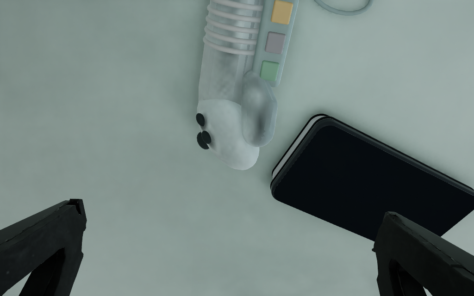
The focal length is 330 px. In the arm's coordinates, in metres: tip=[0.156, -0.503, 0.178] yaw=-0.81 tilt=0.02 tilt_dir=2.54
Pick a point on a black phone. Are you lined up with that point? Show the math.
Black phone: pixel (355, 185)
Where the gripper would land: (239, 83)
Gap right in the picture ≈ 0.093 m
Gap up in the picture ≈ -0.083 m
Picture right, in the arm's axes = (cos(yaw), sin(yaw)) = (cos(-0.81), sin(-0.81)) = (0.689, -0.724)
Picture up, in the arm's axes = (-sin(yaw), cos(yaw)) = (0.724, 0.689)
Move = gap right · picture right + gap up · picture up = 0.093 · (0.689, -0.724) + (-0.083) · (0.724, 0.689) = (0.004, -0.125) m
Goal = tip + move = (0.156, -0.503) + (0.004, -0.125) = (0.160, -0.628) m
Distance to move = √(0.004² + (-0.125)²) = 0.125 m
Lined up (within 0.02 m)? 0.125 ≥ 0.02, so no
